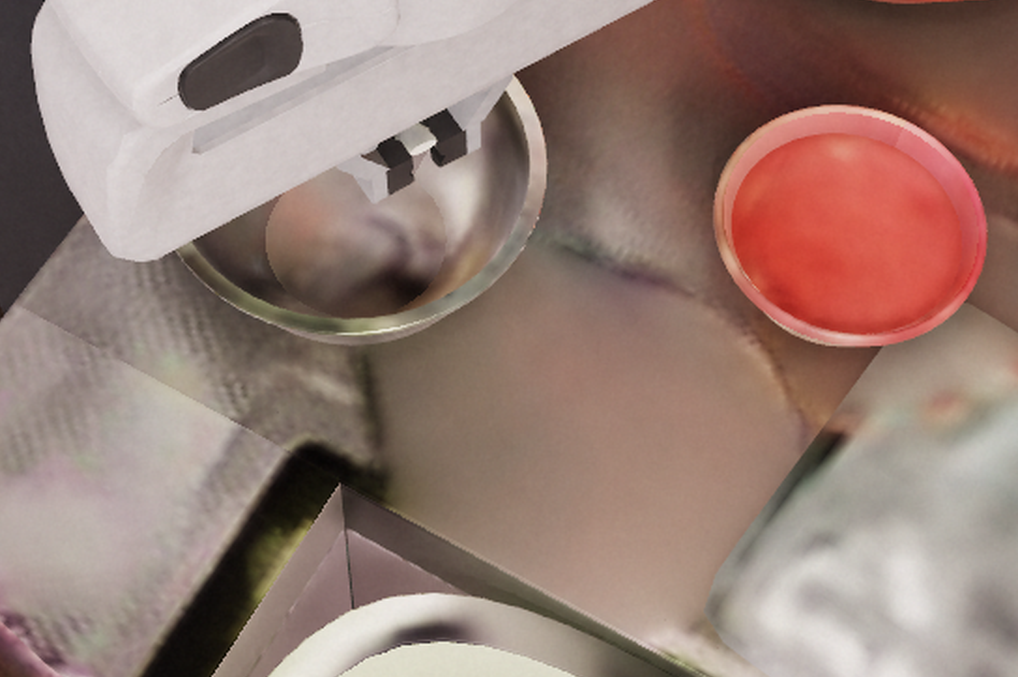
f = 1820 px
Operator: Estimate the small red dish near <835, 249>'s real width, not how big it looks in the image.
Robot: approximately 9.7 cm
